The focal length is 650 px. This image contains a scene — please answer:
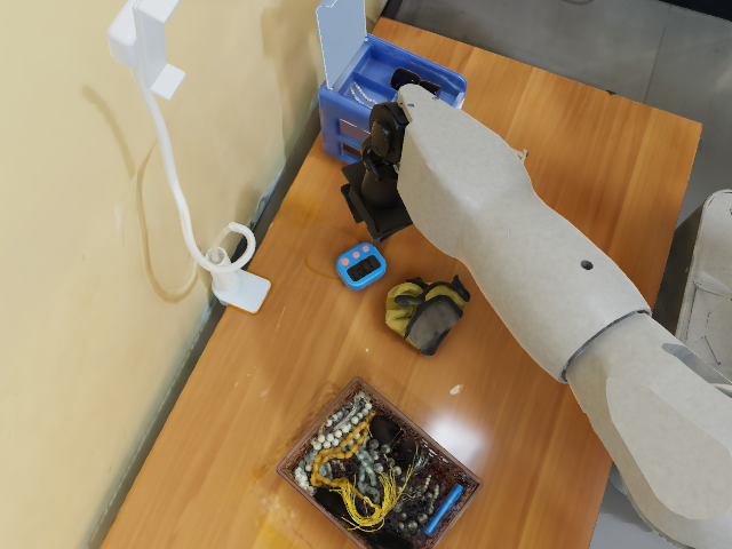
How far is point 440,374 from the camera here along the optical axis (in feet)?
3.068

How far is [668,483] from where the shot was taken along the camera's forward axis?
1.446ft

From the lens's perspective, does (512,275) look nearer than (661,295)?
Yes

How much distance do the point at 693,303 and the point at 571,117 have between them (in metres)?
0.364

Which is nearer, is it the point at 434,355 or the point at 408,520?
the point at 408,520

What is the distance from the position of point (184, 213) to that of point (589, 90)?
786 millimetres

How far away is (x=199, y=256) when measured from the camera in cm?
68.4

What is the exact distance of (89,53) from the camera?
53.7 cm

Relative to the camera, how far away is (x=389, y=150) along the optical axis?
2.270 feet

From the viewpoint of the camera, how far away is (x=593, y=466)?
0.888 meters

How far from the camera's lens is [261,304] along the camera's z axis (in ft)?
3.192

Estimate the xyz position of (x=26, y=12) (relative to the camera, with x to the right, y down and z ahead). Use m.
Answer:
(-0.239, -0.185, 0.458)

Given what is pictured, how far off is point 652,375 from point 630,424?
38mm

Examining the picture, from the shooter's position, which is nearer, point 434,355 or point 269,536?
point 269,536

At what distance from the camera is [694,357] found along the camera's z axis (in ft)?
1.708

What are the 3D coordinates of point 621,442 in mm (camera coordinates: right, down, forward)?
(184, 120, 467)

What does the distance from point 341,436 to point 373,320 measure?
177 mm
